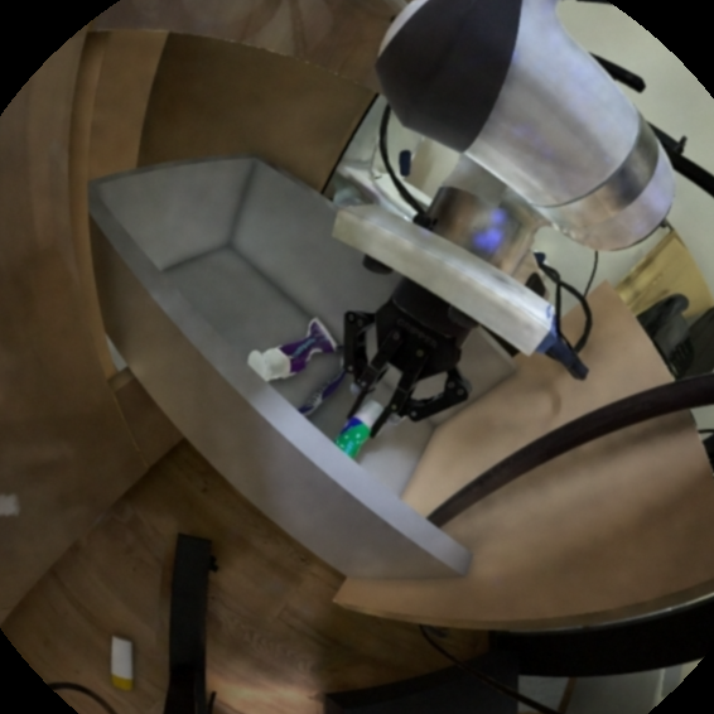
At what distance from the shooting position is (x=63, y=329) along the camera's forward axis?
14.3 centimetres

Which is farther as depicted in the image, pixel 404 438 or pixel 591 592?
pixel 404 438

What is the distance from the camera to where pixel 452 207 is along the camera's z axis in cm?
19.0

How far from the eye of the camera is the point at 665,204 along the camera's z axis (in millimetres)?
85

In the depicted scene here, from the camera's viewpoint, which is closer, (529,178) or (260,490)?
(529,178)

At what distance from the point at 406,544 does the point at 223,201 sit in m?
0.416

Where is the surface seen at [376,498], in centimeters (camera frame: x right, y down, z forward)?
(1.0, 7.2, 14.3)

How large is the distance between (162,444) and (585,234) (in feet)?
1.944

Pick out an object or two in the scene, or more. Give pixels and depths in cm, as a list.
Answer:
- green tube (356, 438): 28.2 cm

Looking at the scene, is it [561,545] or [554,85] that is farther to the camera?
[561,545]

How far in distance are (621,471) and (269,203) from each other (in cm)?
42.5

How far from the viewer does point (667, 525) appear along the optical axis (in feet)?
0.186

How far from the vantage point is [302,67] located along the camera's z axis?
10.00 inches

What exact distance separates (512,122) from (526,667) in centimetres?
98.3

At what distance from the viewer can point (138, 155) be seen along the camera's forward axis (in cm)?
47.1

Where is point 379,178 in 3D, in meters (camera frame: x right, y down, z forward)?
(0.068, -0.579, 0.876)

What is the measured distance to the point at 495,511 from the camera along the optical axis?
0.163m

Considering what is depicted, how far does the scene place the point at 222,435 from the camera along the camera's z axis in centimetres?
18.9
